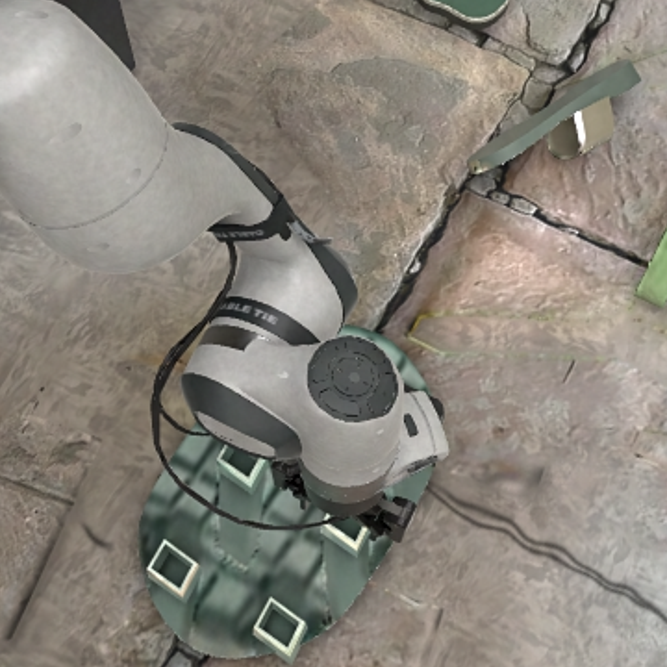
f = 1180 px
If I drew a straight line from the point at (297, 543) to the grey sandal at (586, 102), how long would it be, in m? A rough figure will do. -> 0.6 meters
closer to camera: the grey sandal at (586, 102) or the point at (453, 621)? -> the point at (453, 621)
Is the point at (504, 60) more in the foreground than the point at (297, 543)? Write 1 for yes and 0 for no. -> 0
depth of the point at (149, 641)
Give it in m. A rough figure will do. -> 1.2 meters
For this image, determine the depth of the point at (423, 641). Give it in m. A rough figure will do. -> 1.2 meters
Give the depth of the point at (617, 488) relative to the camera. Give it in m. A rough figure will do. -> 1.3 meters
